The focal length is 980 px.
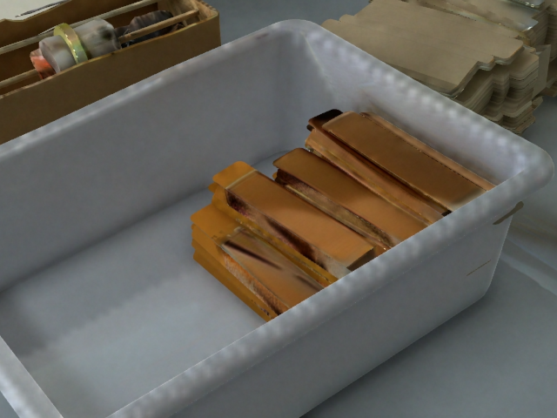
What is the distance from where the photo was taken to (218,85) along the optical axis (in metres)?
0.664

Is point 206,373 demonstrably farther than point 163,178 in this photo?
No

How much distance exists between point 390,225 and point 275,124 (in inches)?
6.66

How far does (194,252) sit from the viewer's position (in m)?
0.643

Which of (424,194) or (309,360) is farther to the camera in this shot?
(424,194)

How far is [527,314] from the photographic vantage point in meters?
0.586

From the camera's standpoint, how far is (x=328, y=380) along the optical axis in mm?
530

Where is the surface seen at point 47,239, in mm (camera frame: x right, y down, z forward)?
(-148, 20, 629)

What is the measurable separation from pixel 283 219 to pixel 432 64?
0.524ft

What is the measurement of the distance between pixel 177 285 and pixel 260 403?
0.142 meters

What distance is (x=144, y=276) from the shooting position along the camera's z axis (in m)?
0.627

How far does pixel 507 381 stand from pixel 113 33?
1.226ft

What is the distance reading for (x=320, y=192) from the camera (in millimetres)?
605

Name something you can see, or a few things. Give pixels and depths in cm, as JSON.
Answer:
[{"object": "long orange-brown block", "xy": [243, 244], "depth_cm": 60.7}, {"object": "card blanks", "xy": [457, 93], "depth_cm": 64.5}]

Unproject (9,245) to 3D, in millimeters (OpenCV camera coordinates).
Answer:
(-168, 22, 613)

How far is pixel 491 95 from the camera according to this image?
0.681 meters

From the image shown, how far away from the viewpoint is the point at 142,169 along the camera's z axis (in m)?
0.654

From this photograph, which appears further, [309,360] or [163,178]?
[163,178]
